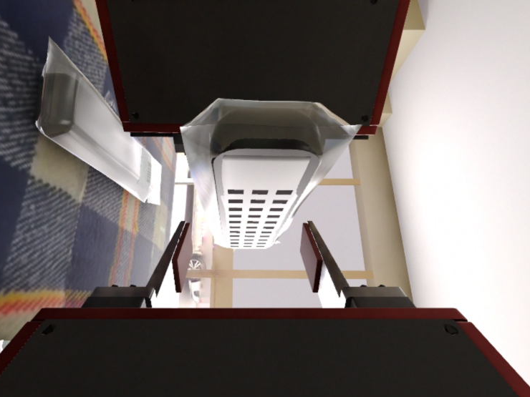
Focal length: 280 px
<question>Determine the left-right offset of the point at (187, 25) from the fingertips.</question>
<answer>32 mm to the left</answer>
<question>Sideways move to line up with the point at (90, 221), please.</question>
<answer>127 mm to the left</answer>
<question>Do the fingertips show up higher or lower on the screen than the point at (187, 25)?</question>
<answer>lower</answer>
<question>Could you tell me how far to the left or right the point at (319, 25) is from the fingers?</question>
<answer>38 mm to the right</answer>
